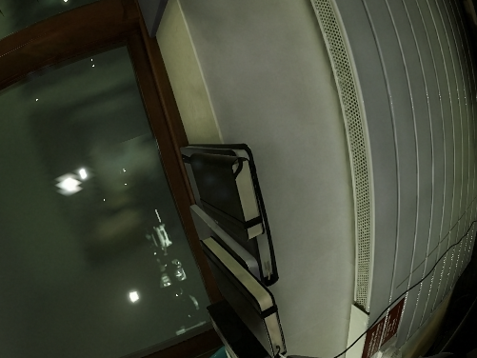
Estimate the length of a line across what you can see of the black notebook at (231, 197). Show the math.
True size ≈ 7.7 cm
Opposite edges: (214, 154), (249, 239)
Size in the image = √((249 − 214)² + (239 − 154)²) = 92 px
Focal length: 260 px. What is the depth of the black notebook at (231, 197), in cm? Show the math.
Depth = focal length × true size ÷ size in the image = 260 × 7.7 ÷ 92 = 21.8 cm
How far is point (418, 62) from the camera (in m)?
0.29
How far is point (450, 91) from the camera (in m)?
0.35
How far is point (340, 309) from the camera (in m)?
0.42
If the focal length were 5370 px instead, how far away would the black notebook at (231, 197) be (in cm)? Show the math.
Depth = focal length × true size ÷ size in the image = 5370 × 7.7 ÷ 92 = 449.4 cm
